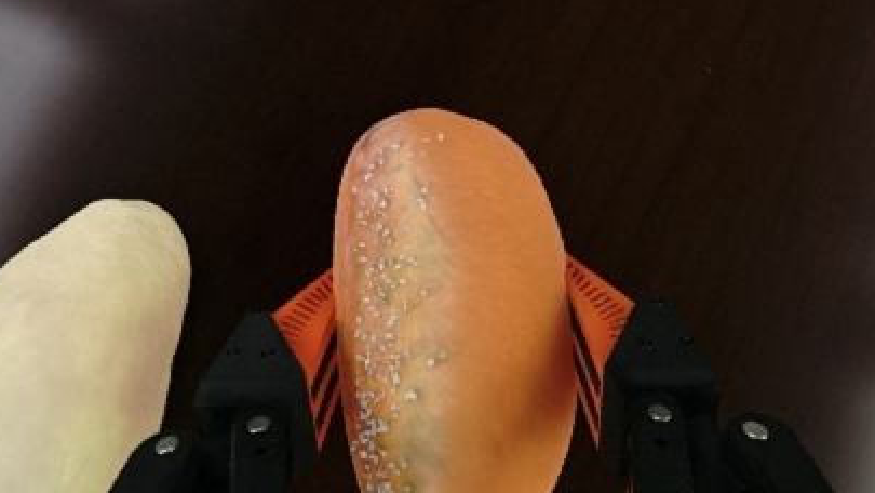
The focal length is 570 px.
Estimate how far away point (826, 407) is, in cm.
21.8
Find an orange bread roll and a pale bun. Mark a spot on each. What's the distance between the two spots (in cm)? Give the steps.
Orange bread roll: pixel (413, 195), depth ≈ 16.2 cm
Pale bun: pixel (33, 403), depth ≈ 16.9 cm
Offset across the image ≈ 12.8 cm
Depth offset = 16.9 - 16.2 = 0.7 cm
Distance = √(offset across the image² + depth offset²) = √(12.8² + 0.7²) = 12.8 cm
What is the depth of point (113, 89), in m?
0.250
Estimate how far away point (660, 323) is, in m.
0.150
